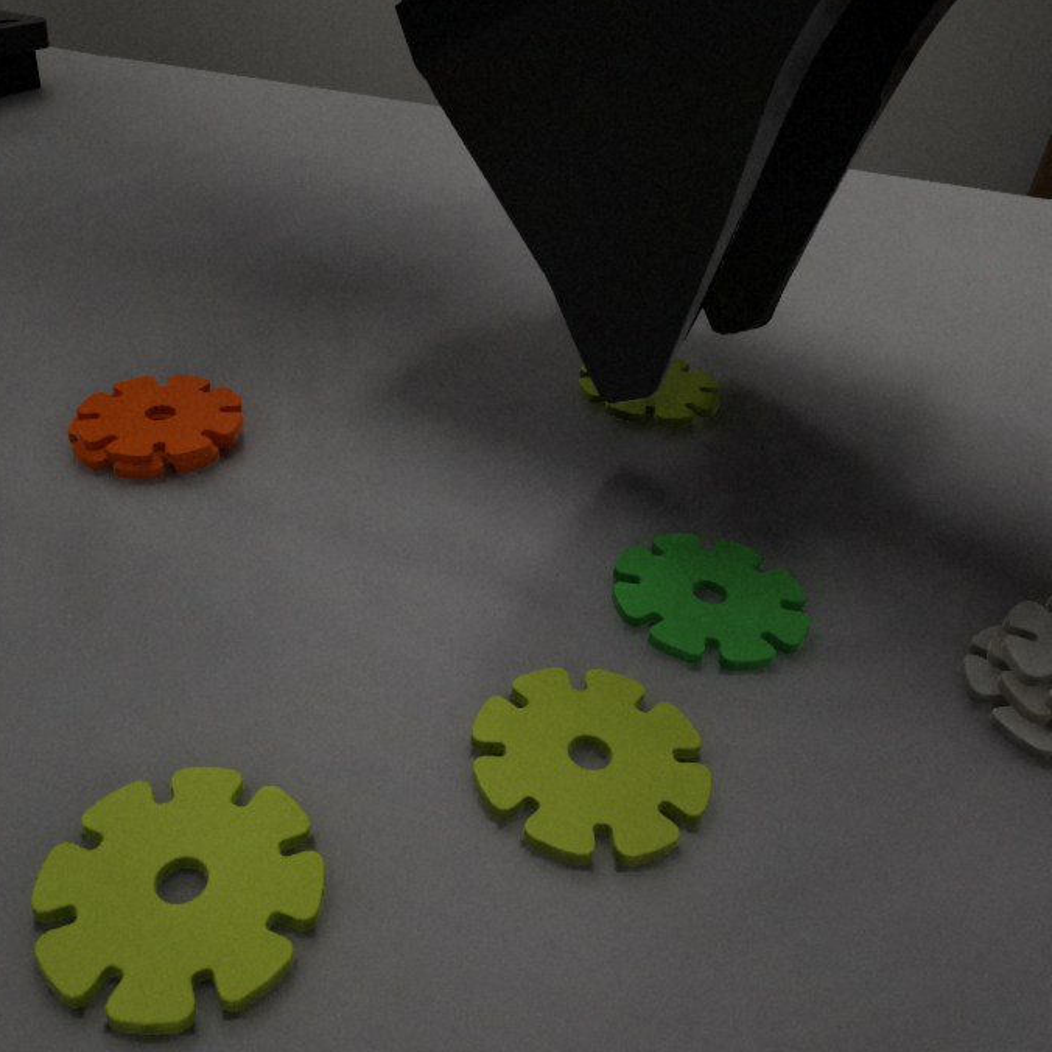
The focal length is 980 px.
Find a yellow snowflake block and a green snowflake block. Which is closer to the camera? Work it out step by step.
Yellow snowflake block: at (640, 789), depth ≈ 12.5 cm
Green snowflake block: at (774, 617), depth ≈ 15.5 cm
Depths: 12.5 < 15.5
Answer: yellow snowflake block
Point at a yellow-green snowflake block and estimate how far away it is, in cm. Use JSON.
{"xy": [254, 869], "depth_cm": 11.2}
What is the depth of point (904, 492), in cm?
19.4
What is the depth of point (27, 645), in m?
0.143
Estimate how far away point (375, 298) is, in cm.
25.7
